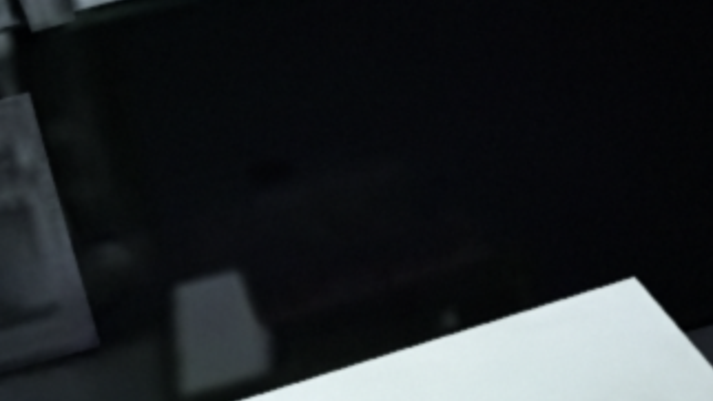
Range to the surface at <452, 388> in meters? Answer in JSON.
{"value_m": 1.5}
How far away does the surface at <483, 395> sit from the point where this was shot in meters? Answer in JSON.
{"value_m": 1.5}
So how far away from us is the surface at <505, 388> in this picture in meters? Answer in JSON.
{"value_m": 1.5}
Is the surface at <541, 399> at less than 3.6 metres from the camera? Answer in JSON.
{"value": true}
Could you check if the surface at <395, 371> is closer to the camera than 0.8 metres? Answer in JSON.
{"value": false}
